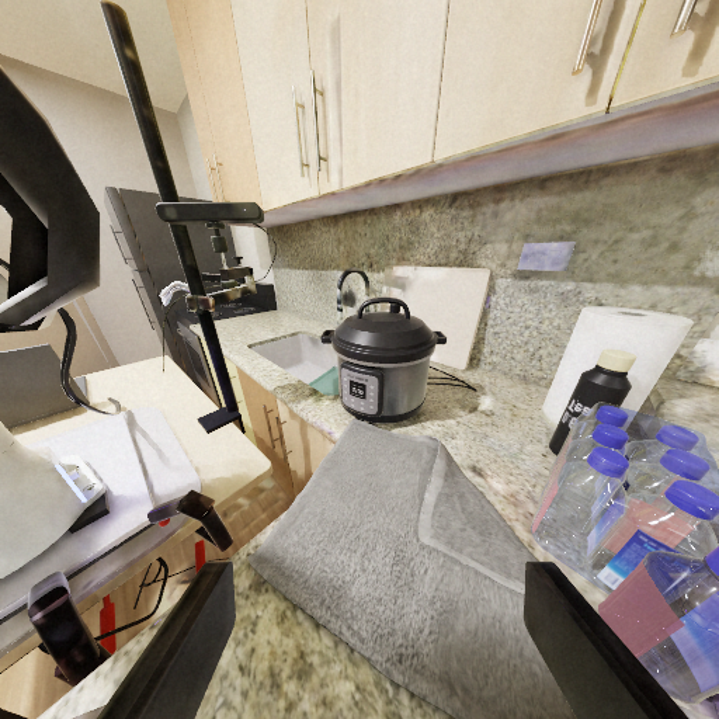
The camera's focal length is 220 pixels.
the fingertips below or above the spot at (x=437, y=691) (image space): above
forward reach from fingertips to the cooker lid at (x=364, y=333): 42.7 centimeters
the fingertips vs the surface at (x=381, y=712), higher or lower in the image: higher
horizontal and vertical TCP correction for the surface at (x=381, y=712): 1.5 centimeters to the right / 28.1 centimeters down
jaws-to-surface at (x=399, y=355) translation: 7.9 centimeters to the right / 4.2 centimeters up / 39.8 centimeters forward
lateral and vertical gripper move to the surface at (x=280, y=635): 9.7 centimeters to the left / 26.5 centimeters down
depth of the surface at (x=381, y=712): 21.4 centimeters
